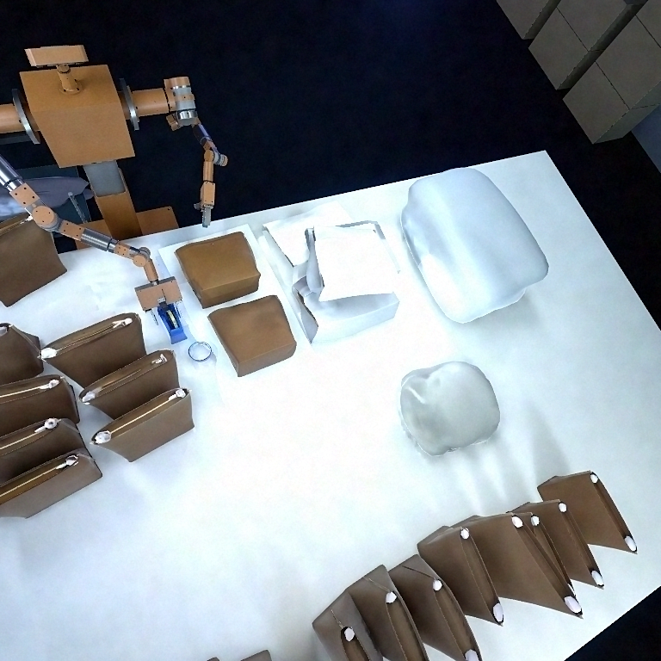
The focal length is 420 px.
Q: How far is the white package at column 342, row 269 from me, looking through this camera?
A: 1.74 m.
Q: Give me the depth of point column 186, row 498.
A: 1.62 m.
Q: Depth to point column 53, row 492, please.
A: Looks like 1.41 m.
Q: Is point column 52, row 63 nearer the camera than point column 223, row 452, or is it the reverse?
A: Pretty sure it's point column 52, row 63.
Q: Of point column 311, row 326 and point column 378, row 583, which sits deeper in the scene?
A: It's point column 311, row 326.
